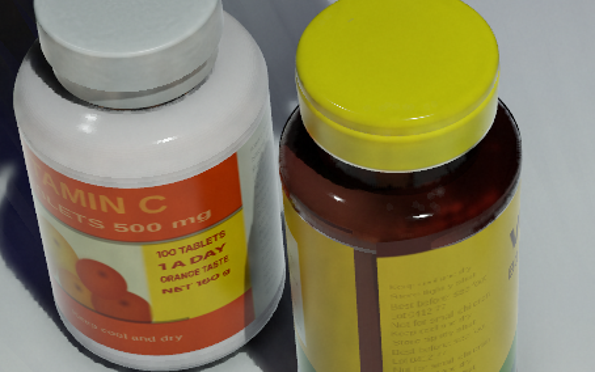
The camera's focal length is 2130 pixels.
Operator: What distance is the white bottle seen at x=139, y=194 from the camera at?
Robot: 454 mm
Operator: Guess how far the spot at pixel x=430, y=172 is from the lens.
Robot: 419 mm
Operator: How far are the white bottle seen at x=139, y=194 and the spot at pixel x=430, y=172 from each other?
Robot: 70 mm
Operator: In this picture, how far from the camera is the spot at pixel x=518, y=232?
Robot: 446 mm
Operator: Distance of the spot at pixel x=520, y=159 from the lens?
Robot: 433 mm
